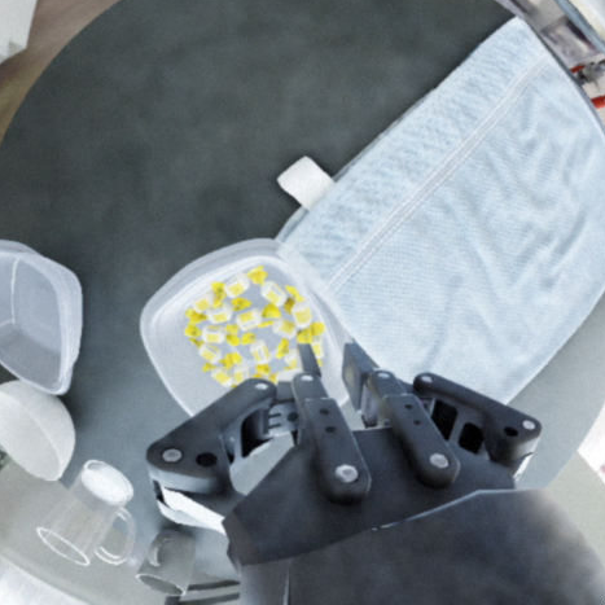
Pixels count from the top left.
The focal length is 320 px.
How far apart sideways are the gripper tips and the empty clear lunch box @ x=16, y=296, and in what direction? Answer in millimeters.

378 left

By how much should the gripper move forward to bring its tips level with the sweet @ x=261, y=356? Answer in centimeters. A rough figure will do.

13

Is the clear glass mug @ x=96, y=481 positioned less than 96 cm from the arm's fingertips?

yep

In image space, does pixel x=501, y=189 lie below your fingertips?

nope

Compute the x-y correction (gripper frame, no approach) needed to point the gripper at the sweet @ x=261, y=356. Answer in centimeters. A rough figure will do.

4 left and 6 down

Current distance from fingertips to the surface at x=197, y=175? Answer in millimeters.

210

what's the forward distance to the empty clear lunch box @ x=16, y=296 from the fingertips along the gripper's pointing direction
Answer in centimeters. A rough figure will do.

18

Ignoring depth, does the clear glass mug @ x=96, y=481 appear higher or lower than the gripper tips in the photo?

lower

